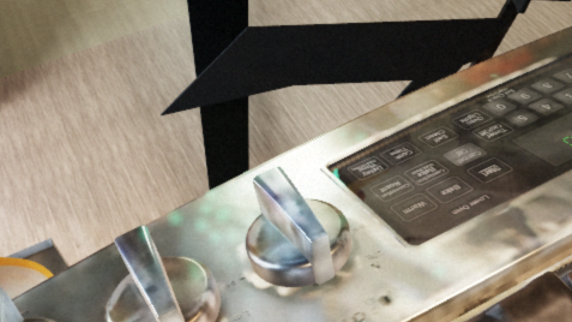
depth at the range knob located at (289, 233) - 258 mm.
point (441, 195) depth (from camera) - 305 mm.
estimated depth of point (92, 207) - 1338 mm.
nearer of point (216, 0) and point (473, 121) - Point (473, 121).
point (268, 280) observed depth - 263 mm.
